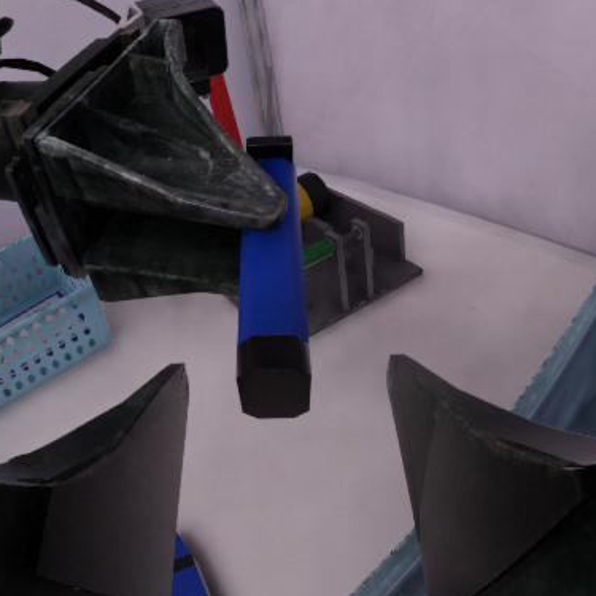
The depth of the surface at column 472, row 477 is 3.3 inches.
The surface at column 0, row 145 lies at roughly 7.1 inches from the camera.
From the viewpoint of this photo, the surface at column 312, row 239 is 25.5 inches away.
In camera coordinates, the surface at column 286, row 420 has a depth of 17.3 inches.
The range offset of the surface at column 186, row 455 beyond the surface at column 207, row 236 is 9.3 inches.
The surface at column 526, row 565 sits 2.5 inches from the camera.
